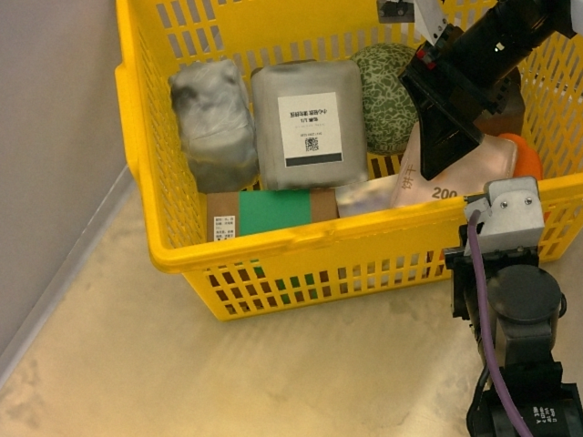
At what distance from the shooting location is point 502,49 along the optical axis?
1.131m

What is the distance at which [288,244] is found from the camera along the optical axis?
1.078m

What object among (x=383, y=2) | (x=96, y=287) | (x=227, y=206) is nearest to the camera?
(x=383, y=2)

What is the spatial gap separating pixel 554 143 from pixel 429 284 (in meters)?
0.197

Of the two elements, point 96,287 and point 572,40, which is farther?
point 96,287

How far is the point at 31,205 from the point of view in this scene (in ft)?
4.078

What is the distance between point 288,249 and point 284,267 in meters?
0.091

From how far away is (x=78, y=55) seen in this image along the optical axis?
3.970 feet

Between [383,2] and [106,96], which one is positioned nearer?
[383,2]

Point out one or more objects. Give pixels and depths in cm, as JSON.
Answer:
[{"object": "grey package", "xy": [325, 146], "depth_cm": 122.9}, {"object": "yellow plastic basket", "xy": [290, 250], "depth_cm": 108.1}, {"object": "grey plastic bag", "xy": [195, 88], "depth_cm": 126.6}]

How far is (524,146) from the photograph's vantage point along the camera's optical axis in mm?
1262

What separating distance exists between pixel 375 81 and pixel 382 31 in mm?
87

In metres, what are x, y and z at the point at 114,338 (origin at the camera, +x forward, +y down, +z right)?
(1.303, 0.128, -0.189)

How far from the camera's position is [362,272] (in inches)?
48.26

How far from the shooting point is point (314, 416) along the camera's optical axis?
125.0 centimetres

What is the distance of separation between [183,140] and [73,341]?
0.816 ft

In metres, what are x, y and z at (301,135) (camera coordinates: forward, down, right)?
(1.223, -0.083, 0.010)

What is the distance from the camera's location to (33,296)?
132.4 centimetres
